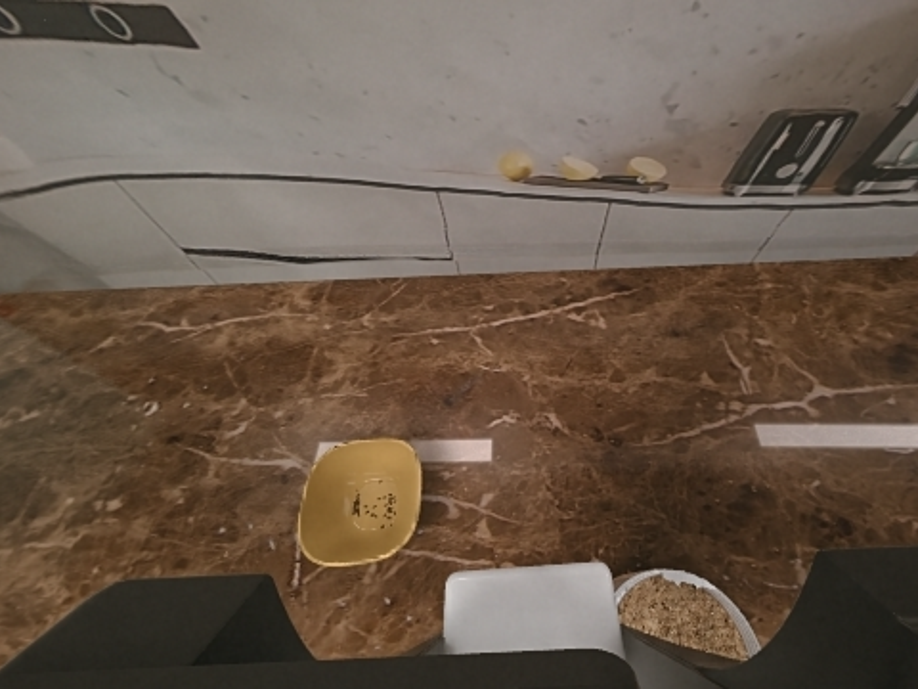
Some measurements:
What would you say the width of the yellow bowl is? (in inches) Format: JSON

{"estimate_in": 3.6}

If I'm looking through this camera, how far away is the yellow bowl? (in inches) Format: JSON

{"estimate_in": 13.4}

